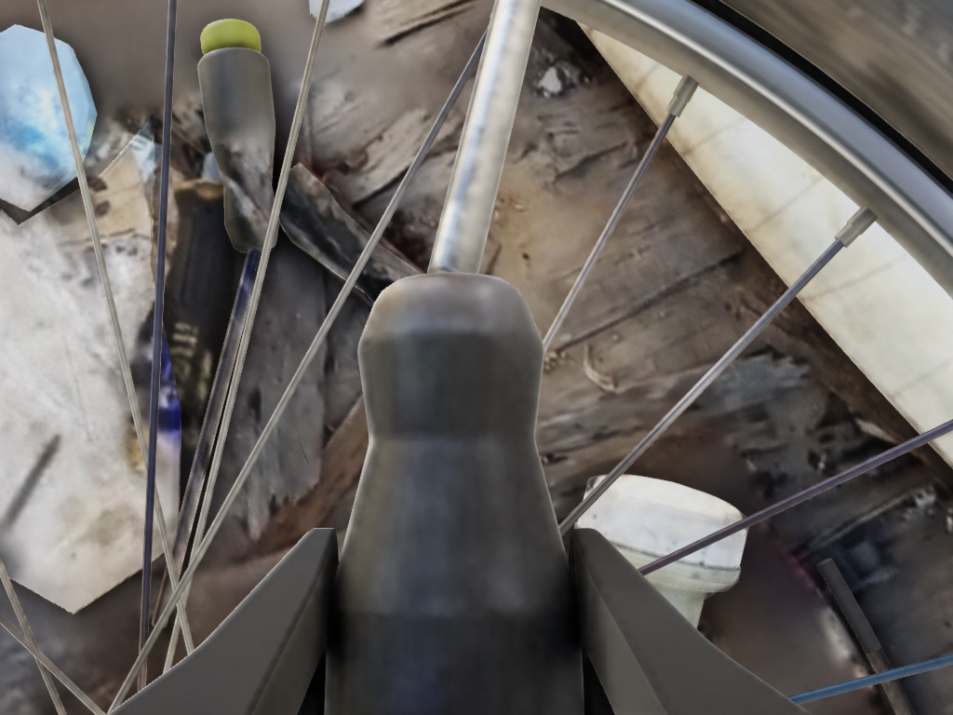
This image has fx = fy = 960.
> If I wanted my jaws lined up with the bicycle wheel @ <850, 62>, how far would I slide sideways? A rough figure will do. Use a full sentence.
The left/right gap between the gripper fingers and the bicycle wheel @ <850, 62> measures 0.08 m to the right.
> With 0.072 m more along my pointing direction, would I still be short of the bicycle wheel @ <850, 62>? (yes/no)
Yes
